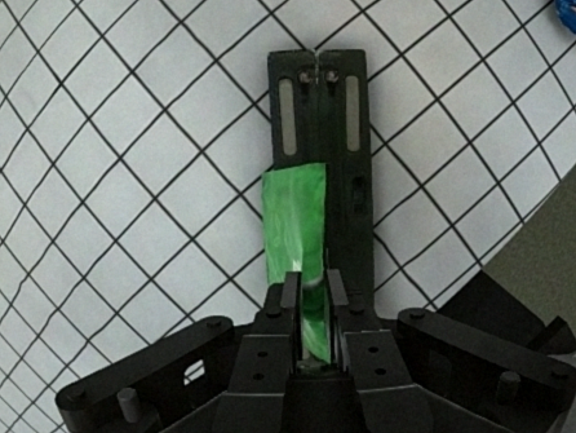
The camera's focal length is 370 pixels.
### Give me the depth of the spot at pixel (434, 17).
Approximately 21.0cm

### The spot at pixel (102, 88) — depth?
Approximately 22.7cm

### Estimate the distance from the camera to the spot at pixel (407, 145).
Approximately 23.1cm

### Is the distance from the camera to the spot at pixel (18, 242) greater than the distance to the spot at pixel (438, 4)? Write 1 for yes and 0 for no.
1

### What's the depth of the spot at pixel (40, 213) in this frame?
Approximately 25.0cm

